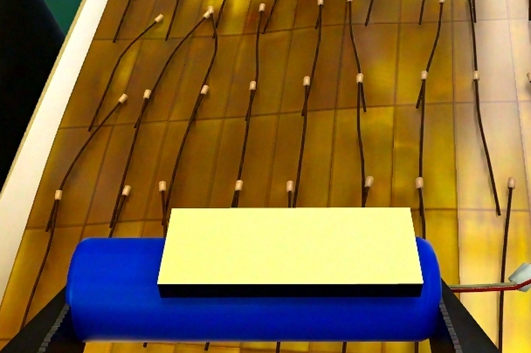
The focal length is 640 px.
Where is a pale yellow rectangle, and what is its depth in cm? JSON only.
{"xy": [267, 242], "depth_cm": 11.4}
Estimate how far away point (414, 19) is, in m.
0.28
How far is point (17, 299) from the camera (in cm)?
23.4
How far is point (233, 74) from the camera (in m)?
0.28
